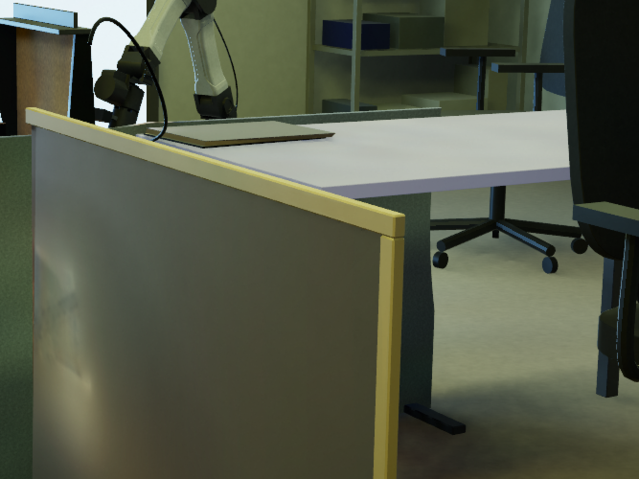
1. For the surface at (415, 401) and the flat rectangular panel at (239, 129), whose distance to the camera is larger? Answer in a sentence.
Between the flat rectangular panel at (239, 129) and the surface at (415, 401), the one that lies farther from the camera is the surface at (415, 401).
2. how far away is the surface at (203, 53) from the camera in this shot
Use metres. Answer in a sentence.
The estimated depth of the surface at (203, 53) from the camera is 3.73 m.
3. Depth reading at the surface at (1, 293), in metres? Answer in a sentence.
The surface at (1, 293) has a depth from the camera of 3.19 m.
